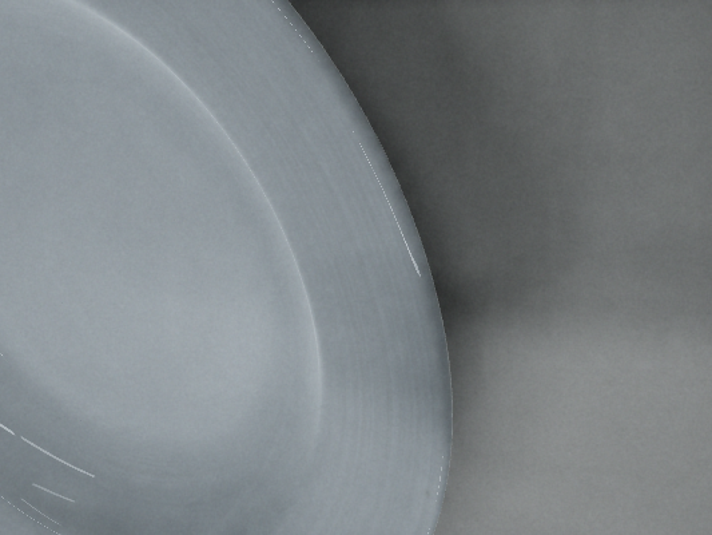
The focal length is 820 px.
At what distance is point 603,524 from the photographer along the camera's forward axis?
0.184 metres

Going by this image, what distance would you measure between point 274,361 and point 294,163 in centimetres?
6.7

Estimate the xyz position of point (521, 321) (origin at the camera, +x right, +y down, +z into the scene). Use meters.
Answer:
(0.035, 0.011, 0.172)

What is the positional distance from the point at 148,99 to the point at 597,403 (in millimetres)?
116

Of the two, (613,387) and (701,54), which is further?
(613,387)

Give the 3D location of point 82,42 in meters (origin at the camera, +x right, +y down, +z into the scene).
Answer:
(-0.059, -0.049, 0.177)

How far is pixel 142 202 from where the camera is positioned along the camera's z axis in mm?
191

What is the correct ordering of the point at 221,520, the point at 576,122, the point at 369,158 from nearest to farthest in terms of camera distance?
the point at 369,158 < the point at 576,122 < the point at 221,520

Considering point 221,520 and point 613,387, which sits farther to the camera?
point 221,520

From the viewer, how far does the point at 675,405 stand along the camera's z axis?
165mm

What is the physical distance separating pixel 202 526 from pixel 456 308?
0.092 metres

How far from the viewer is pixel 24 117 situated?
0.197 meters

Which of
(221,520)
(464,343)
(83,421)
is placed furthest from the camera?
(83,421)

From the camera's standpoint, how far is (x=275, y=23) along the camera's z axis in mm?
128

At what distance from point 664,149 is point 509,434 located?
0.073m

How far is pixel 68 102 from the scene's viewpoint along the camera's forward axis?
18.9 cm

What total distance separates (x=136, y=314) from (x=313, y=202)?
0.084m

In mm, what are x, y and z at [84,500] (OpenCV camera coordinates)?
(-77, 66, 234)

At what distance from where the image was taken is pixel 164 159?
0.184 m

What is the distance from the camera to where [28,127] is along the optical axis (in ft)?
0.648

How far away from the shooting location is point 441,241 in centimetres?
17.2

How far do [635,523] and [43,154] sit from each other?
161 mm

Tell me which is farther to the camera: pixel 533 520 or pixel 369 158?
pixel 533 520
